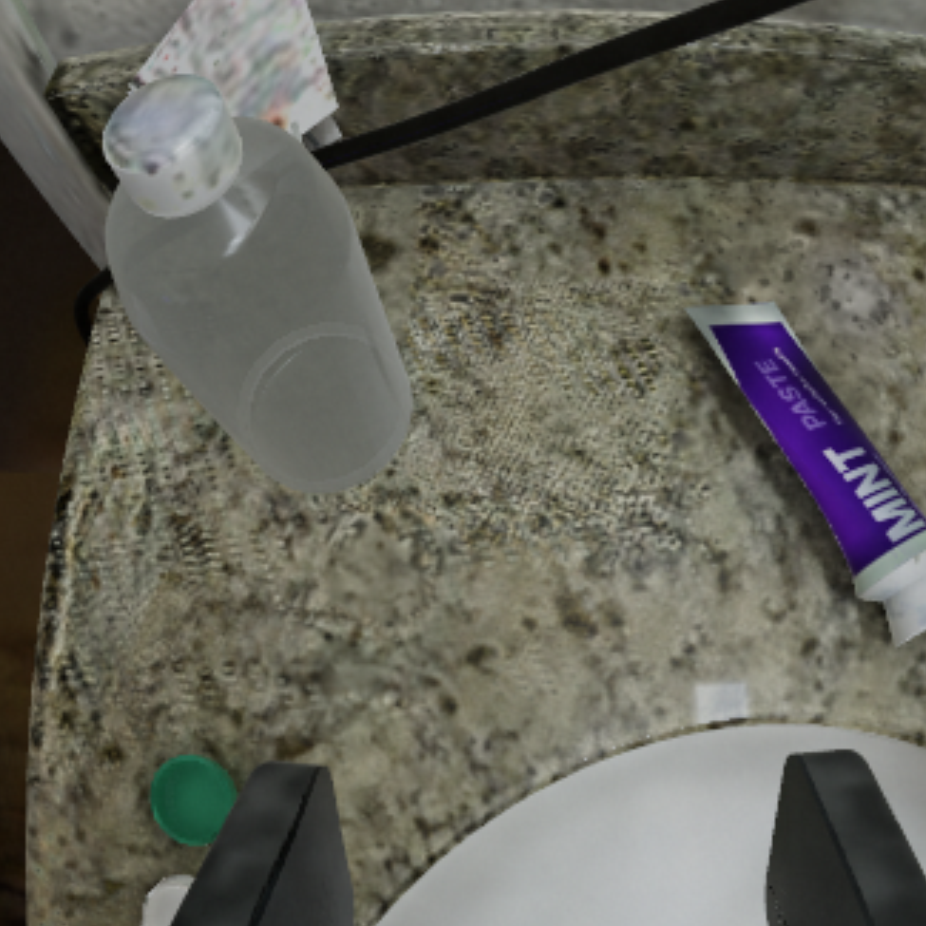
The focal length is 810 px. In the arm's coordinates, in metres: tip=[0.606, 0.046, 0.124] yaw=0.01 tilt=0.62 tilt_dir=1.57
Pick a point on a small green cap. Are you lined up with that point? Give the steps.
Small green cap: at (203, 787)
Going straight down, the gripper lands at: (554, 773)
Offset right in the picture ~ -0.120 m
Offset up in the picture ~ -0.013 m
Picture right, in the arm's axes = (cos(yaw), sin(yaw)) = (cos(0.01), sin(0.01)) = (1.000, 0.010)
Picture up, in the arm's axes = (-sin(yaw), cos(yaw)) = (-0.010, 1.000)
Move = offset right * picture right + offset up * picture up = -0.120 * (1.000, 0.010) + (-0.013) * (-0.010, 1.000) = (-0.120, -0.014) m
Target = tip + move = (0.606, 0.046) + (-0.120, -0.014) = (0.486, 0.032) m
Distance to move = sqrt((-0.120)**2 + (-0.014)**2) = 0.121 m
Lined up (within 0.02 m)? 0.121 >= 0.02, so no
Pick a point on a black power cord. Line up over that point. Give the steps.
Black power cord: at (639, 44)
Going straight down, the gripper lands at: (554, 773)
Offset right in the picture ~ 0.021 m
Offset up in the picture ~ 0.164 m
Picture right, in the arm's axes = (cos(yaw), sin(yaw)) = (cos(0.01), sin(0.01)) = (1.000, 0.010)
Picture up, in the arm's axes = (-sin(yaw), cos(yaw)) = (-0.010, 1.000)
Move = offset right * picture right + offset up * picture up = 0.021 * (1.000, 0.010) + 0.164 * (-0.010, 1.000) = (0.019, 0.164) m
Target = tip + move = (0.606, 0.046) + (0.019, 0.164) = (0.625, 0.210) m
Distance to move = sqrt(0.019**2 + 0.164**2) = 0.165 m
Lined up already (within 0.02 m)? 0.165 >= 0.02, so no
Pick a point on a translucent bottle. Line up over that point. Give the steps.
Translucent bottle: at (272, 374)
Going straight down, the gripper lands at: (554, 773)
Offset right in the picture ~ -0.072 m
Offset up in the picture ~ 0.098 m
Picture right, in the arm's axes = (cos(yaw), sin(yaw)) = (cos(0.01), sin(0.01)) = (1.000, 0.010)
Picture up, in the arm's axes = (-sin(yaw), cos(yaw)) = (-0.010, 1.000)
Move = offset right * picture right + offset up * picture up = -0.072 * (1.000, 0.010) + 0.098 * (-0.010, 1.000) = (-0.073, 0.097) m
Target = tip + move = (0.606, 0.046) + (-0.073, 0.097) = (0.533, 0.143) m
Distance to move = sqrt((-0.073)**2 + 0.097**2) = 0.121 m
Lined up already (within 0.02 m)? 0.121 >= 0.02, so no
